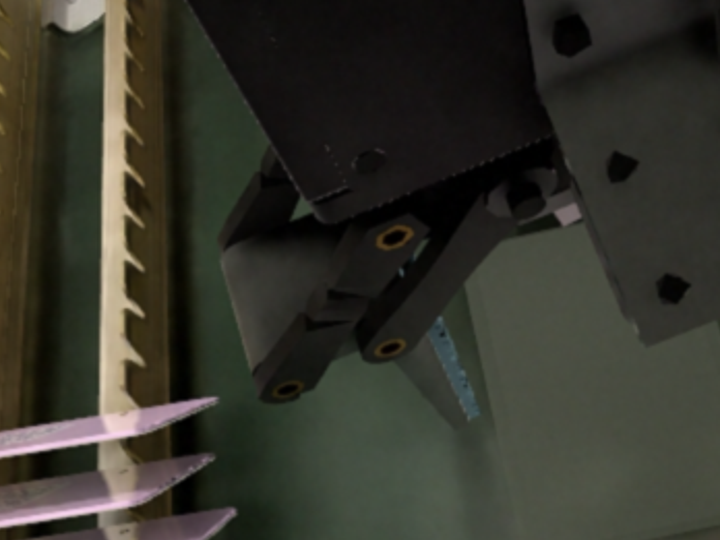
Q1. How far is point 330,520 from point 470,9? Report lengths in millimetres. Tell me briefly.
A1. They're about 177 mm apart.

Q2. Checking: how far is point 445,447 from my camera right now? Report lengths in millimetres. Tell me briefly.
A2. Around 261 mm.

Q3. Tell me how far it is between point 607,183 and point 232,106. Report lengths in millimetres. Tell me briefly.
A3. About 227 mm, straight-line.

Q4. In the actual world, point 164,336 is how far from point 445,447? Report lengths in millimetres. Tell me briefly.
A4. roughly 81 mm

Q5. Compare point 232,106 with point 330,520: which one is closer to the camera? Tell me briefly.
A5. Looks like point 330,520.

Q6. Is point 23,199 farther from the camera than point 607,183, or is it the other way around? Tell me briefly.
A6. Point 23,199, by depth.

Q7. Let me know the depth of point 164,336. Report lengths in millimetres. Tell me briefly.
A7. I'd say 269 mm.

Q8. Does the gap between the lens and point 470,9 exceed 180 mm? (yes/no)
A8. no

